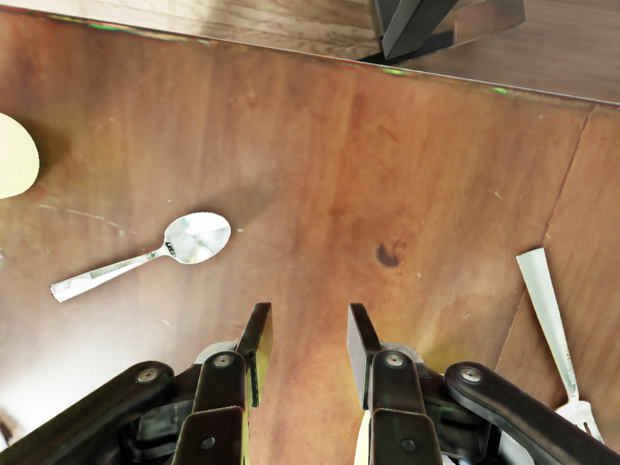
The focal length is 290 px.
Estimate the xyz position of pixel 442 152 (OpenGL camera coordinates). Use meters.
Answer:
(0.085, 0.051, -0.189)

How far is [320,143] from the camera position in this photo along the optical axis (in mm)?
192

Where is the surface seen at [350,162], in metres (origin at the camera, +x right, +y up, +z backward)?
(0.027, 0.046, -0.194)

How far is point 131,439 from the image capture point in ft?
0.24

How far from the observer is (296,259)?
0.21 m

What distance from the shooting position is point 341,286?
21.3 centimetres

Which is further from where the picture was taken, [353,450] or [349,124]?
[353,450]

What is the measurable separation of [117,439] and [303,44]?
101.5 centimetres

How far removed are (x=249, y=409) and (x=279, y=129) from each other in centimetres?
16.0

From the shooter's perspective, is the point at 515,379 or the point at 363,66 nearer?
the point at 363,66

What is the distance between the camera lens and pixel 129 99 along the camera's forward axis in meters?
0.19

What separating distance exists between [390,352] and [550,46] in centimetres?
114.7

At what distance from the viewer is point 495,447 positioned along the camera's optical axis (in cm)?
7.9

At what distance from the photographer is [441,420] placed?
75 mm

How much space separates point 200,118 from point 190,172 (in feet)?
0.12

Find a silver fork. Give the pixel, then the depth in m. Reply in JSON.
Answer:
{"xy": [537, 274], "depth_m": 0.197}

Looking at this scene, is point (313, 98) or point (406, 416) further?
point (313, 98)

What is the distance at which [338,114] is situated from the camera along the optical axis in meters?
0.19

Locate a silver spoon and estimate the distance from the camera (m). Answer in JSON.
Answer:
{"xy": [185, 244], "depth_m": 0.211}
